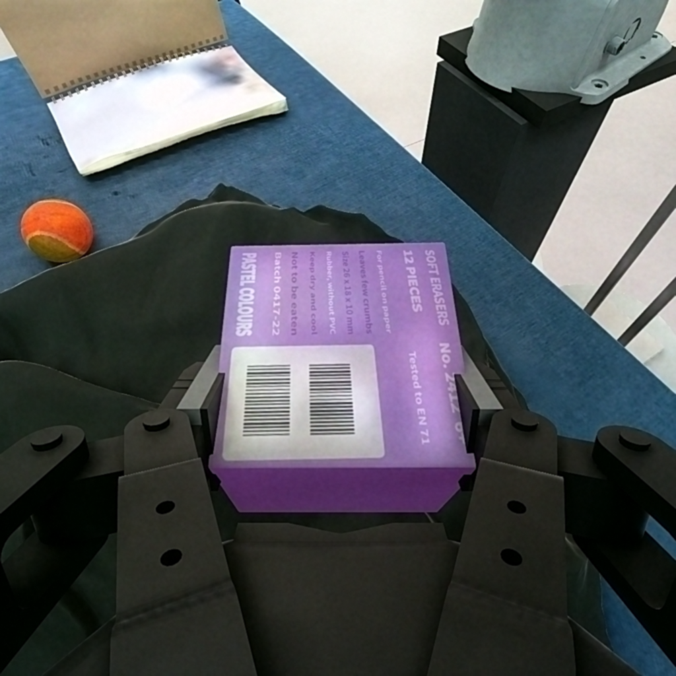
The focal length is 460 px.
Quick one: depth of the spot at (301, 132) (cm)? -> 45.2 centimeters
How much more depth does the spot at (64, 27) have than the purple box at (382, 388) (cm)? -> 34.1 centimeters
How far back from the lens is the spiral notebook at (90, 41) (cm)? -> 46.6 centimeters
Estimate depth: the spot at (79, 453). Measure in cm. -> 8.4 centimeters
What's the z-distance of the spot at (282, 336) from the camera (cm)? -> 11.8 centimeters
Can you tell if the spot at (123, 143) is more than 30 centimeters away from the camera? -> yes
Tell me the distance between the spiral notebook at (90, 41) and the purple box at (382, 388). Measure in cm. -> 54.2 centimeters
